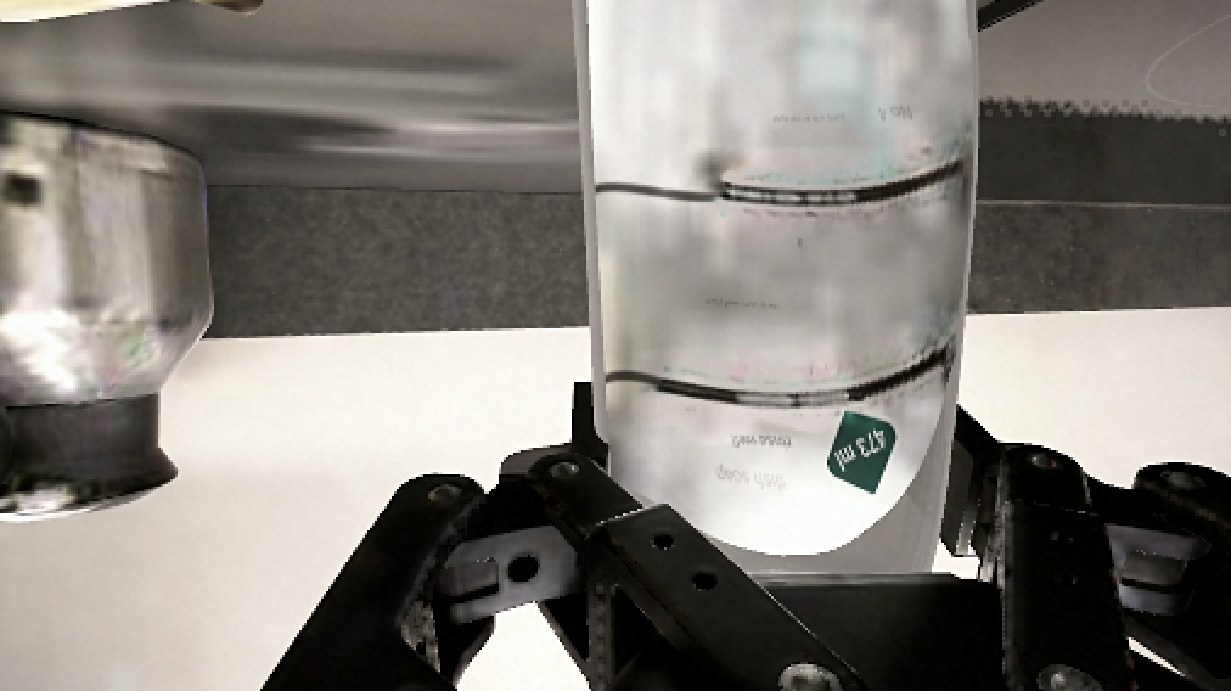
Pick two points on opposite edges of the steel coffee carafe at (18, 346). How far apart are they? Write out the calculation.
Physical size ~ 18.3 cm
Edges: (18, 112), (18, 522)
Apparent size = 522 - 112 = 410 px
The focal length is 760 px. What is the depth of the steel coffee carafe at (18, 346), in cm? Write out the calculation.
Depth = focal length * physical size / apparent size = 760 * 18.3 / 410 = 33.9 cm
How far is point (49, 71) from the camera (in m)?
0.283
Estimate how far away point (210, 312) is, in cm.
42.1
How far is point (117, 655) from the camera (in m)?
0.516
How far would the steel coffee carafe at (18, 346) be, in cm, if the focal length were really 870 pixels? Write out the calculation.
Depth = focal length * physical size / apparent size = 870 * 18.3 / 410 = 38.8 cm
